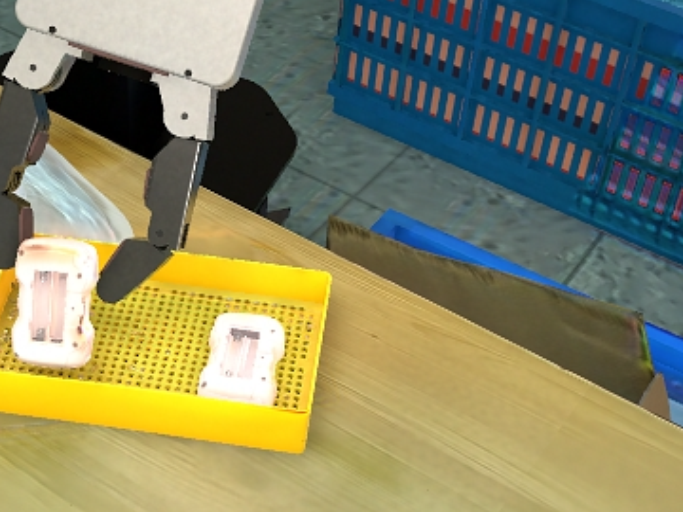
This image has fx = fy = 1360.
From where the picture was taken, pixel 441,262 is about 1.33 metres away.
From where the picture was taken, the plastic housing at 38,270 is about 0.90 metres away.
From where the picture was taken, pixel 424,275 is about 1.36 metres away.
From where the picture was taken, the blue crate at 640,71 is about 2.16 metres away.
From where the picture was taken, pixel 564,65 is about 2.23 metres away.
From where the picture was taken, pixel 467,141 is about 2.42 metres away.
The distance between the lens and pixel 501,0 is 2.21 metres.
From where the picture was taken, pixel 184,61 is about 0.90 metres away.
